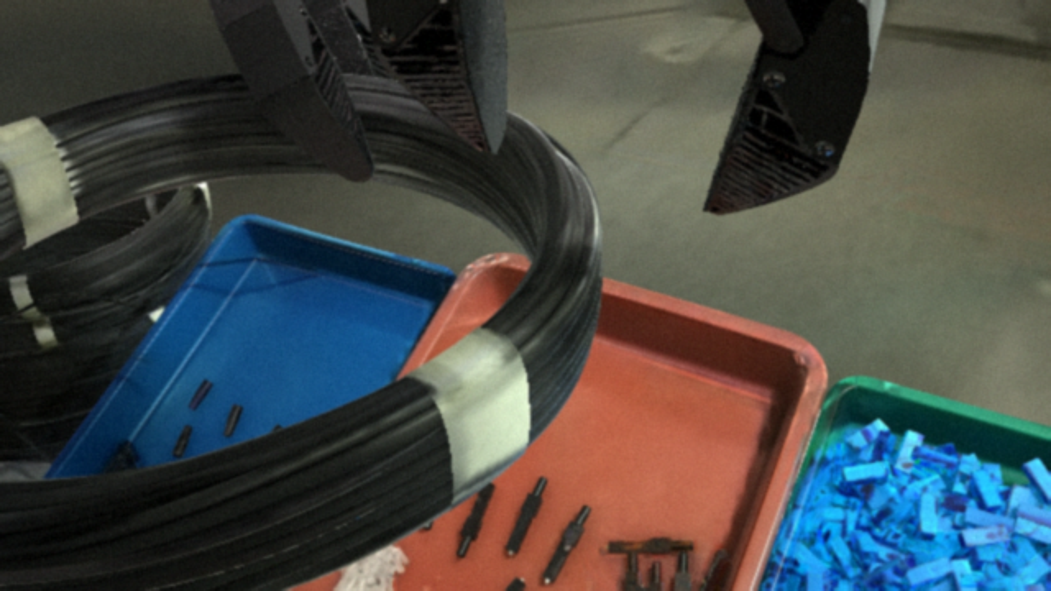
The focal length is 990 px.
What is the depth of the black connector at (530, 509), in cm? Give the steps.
Actual size ~ 5.5 cm
Opposite edges: (510, 554), (544, 478)
Size in the image = sqrt((544 - 510)**2 + (554 - 478)**2) = 83 px
Distance = focal length * actual size / size in the image = 990 * 5.5 / 83 = 65.6 cm
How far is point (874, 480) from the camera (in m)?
0.61
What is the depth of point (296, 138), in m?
0.40
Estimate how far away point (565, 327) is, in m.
0.28
